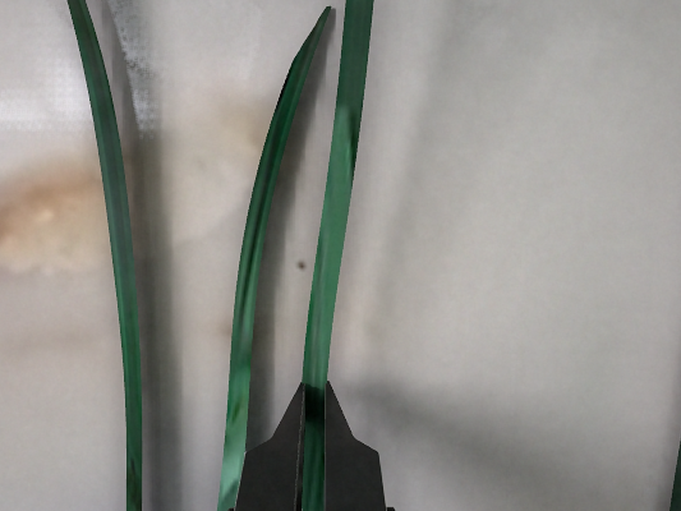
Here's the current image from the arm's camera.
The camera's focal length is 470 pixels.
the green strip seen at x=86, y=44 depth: 13.8cm
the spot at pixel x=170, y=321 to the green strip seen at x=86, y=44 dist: 8.8cm
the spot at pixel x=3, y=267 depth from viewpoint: 14.7cm
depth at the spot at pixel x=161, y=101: 14.7cm
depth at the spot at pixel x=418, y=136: 14.9cm
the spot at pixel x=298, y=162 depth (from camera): 14.8cm
